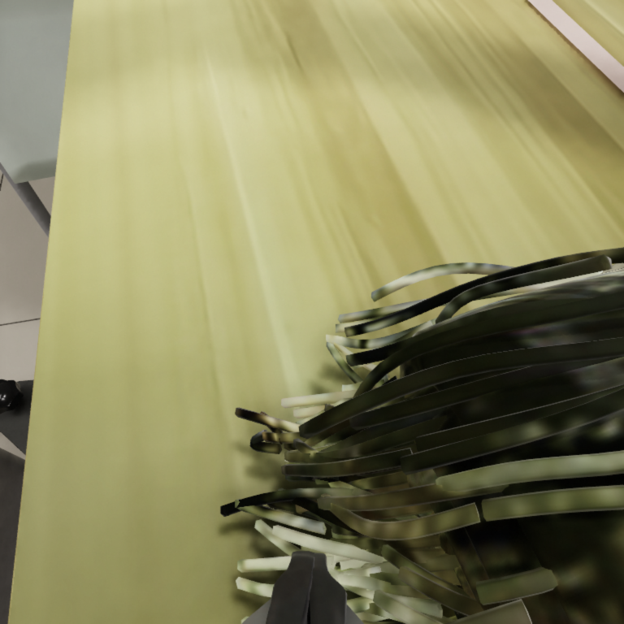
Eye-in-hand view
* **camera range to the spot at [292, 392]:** 18.6 cm
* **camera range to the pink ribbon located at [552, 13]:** 35.4 cm
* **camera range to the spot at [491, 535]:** 8.2 cm
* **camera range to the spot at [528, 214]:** 24.2 cm
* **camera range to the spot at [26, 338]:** 102.2 cm
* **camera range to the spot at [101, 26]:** 33.2 cm
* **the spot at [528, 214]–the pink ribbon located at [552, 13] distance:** 22.5 cm
